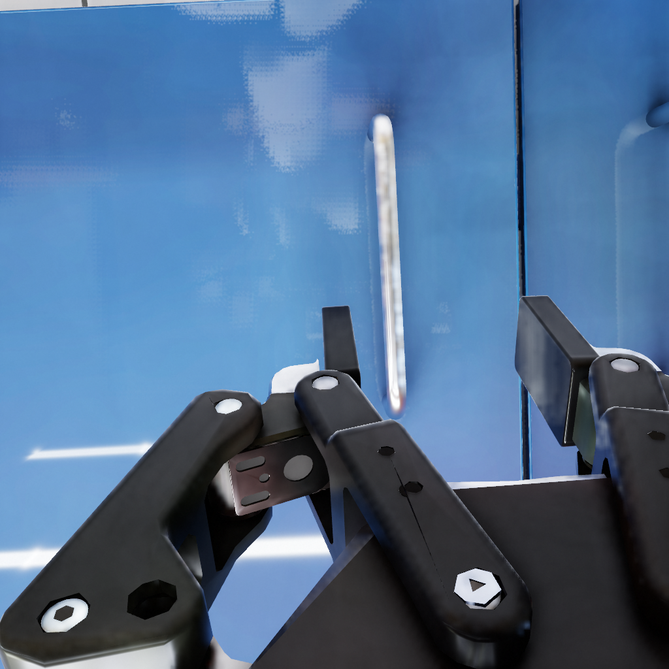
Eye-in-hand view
Depth order question: does the surface at (345, 286) come after the surface at (270, 470) going away from the camera? -> Yep.
Need depth of the surface at (523, 211) from the camera. -> I'd estimate 25.3 cm.
Give the depth of the surface at (14, 357) relative to the camera. -> The surface at (14, 357) sits about 25.3 cm away.
Please verify whether the lens is less than 40 cm from the surface at (172, 363). -> Yep.
Estimate depth: the surface at (616, 79). -> Roughly 24.8 cm from the viewpoint.
